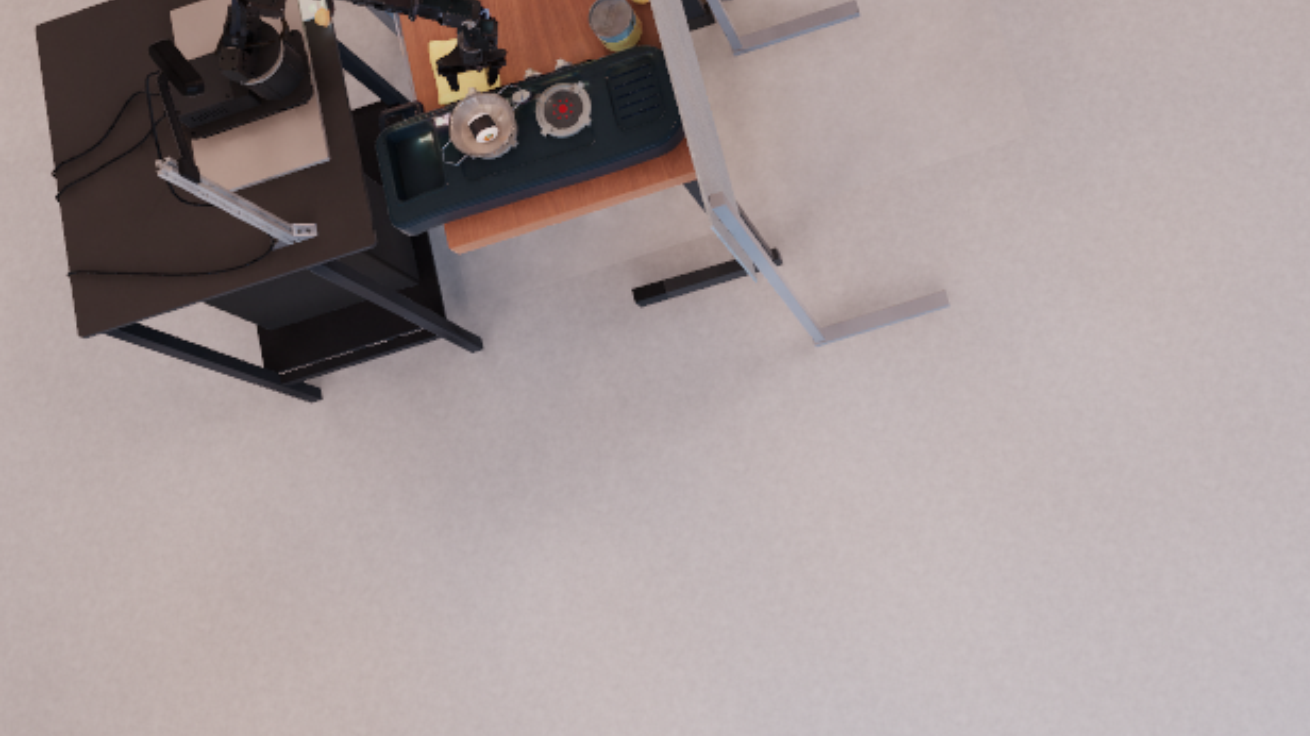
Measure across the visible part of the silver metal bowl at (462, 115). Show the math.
Physical size ≈ 9.3 cm
Edge pixels: (474, 155), (489, 91)
Apparent size = √((489 − 474)² + (155 − 91)²) = 66 px
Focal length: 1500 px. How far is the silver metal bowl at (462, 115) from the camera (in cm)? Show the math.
Depth = focal length × physical size ÷ apparent size = 1500 × 9.3 ÷ 66 = 211.4 cm
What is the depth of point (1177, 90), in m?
2.806
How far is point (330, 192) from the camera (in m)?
2.230
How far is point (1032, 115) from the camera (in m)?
2.838
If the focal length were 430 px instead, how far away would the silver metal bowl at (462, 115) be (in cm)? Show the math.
Depth = focal length × physical size ÷ apparent size = 430 × 9.3 ÷ 66 = 60.6 cm
